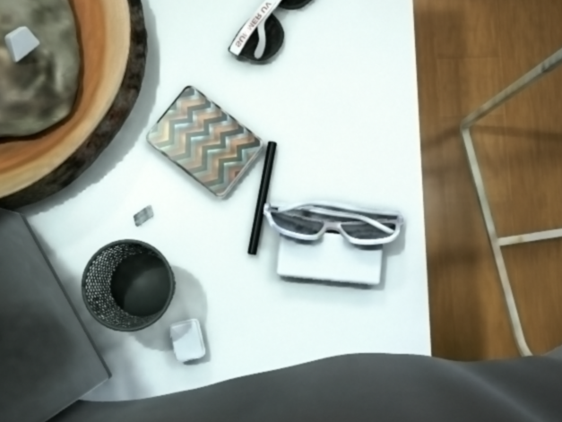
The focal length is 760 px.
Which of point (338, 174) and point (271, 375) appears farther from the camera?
point (338, 174)

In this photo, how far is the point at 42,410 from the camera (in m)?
0.55

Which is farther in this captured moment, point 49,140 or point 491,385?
point 49,140

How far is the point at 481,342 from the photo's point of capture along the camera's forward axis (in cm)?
157.1

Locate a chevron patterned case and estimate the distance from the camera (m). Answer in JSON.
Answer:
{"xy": [220, 146], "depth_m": 0.819}

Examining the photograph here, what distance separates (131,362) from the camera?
2.662 ft

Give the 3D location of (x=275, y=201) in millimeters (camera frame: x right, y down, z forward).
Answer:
(-6, -11, 832)

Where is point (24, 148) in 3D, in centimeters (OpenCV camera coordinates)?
(-25.7, -6.3, 76.3)

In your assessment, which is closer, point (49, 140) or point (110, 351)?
point (49, 140)

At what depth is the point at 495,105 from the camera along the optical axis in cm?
139.2

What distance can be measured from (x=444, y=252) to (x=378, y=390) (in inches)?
43.75

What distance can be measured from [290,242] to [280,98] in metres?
0.16

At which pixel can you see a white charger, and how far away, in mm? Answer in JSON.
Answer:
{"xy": [184, 333], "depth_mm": 787}

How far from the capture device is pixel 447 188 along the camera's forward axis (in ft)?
5.25

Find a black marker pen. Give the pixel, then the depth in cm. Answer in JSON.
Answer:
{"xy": [267, 170], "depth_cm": 82.4}

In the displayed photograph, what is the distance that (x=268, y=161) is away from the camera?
2.707ft

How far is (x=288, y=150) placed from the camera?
2.747 feet

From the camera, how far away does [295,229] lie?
792 mm

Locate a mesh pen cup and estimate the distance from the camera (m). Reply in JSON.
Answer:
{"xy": [137, 299], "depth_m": 0.812}

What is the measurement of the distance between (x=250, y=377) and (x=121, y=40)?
0.36 m

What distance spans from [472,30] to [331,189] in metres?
0.95
